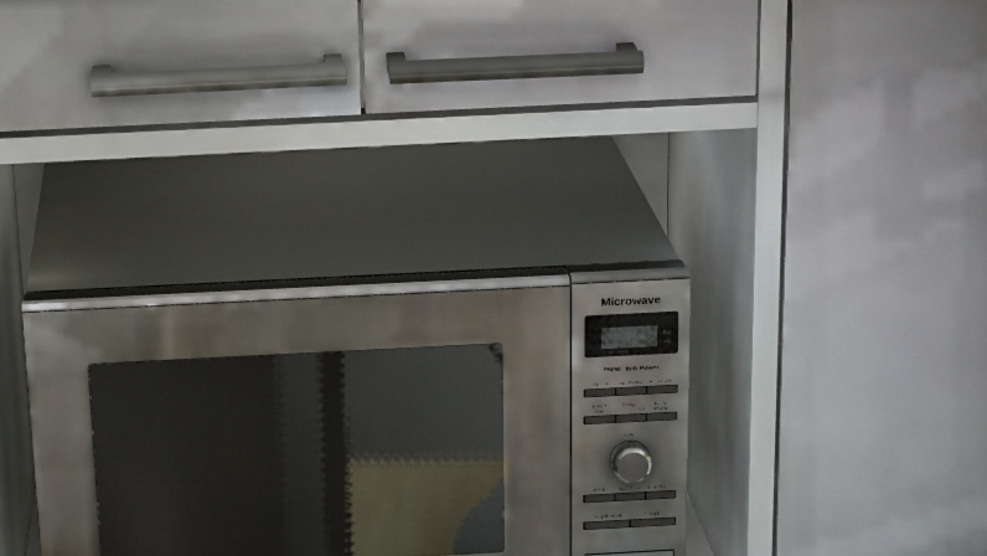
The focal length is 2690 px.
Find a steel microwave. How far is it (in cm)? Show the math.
Pixel: (380, 303)
Edges: (28, 402), (689, 366)
Span in the image = √((689 - 28)² + (402 - 366)²) = 662 px
Actual span ≈ 47.4 cm
Distance = focal length · actual span / span in the image = 2690 · 47.4 / 662 = 192.6 cm
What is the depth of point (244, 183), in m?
2.144
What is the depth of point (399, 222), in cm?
203.9
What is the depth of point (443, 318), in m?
1.912
